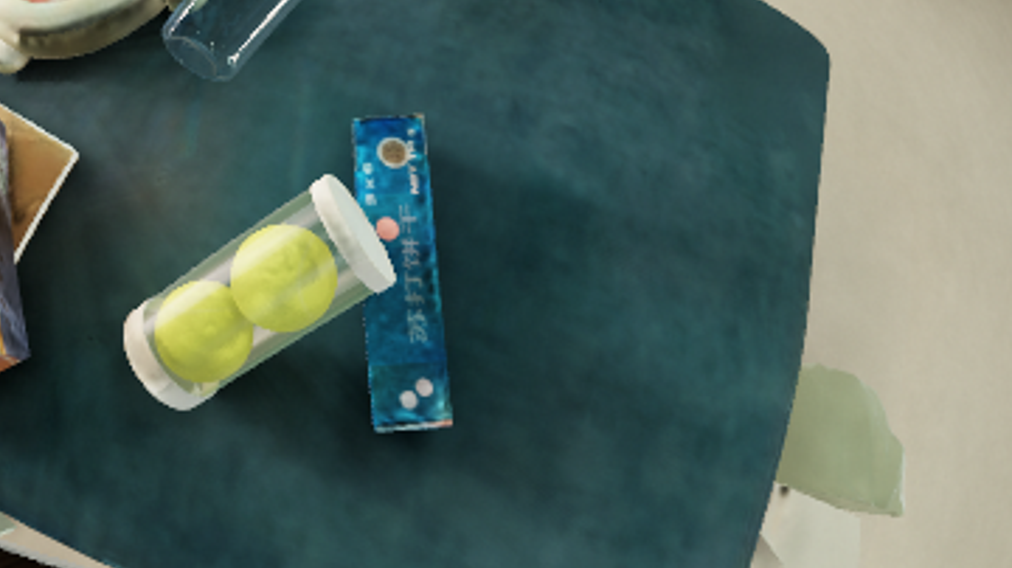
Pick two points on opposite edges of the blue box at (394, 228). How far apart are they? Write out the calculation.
Physical size ≈ 20.6 cm
Opposite edges: (384, 115), (413, 429)
Size in pixels = √((413 − 384)² + (429 − 115)²) = 315 px
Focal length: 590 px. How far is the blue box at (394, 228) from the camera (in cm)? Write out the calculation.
Depth = focal length × physical size / size in pixels = 590 × 20.6 / 315 = 38.6 cm
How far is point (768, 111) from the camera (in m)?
0.49
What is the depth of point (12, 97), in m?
0.37
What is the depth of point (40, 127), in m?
0.38
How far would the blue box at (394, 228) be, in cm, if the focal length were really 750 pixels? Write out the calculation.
Depth = focal length × physical size / size in pixels = 750 × 20.6 / 315 = 49.0 cm
